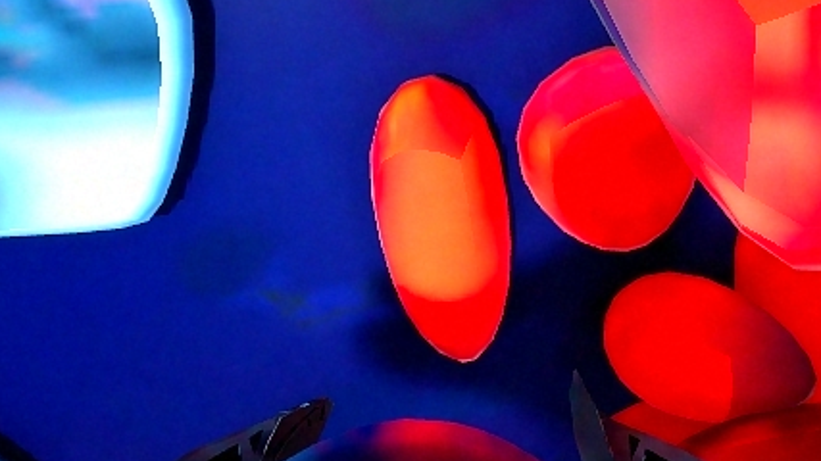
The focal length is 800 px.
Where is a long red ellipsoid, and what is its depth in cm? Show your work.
Position in the image: (468, 260)
Edges: (378, 231), (507, 207)
Size in pixels = sqrt((507 - 378)^2 + (231 - 207)^2) = 131 px
True size ≈ 4.2 cm
Distance = focal length * true size / size in pixels = 800 * 4.2 / 131 = 25.6 cm
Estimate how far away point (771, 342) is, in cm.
24.0
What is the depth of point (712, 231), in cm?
27.9
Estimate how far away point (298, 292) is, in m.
0.29
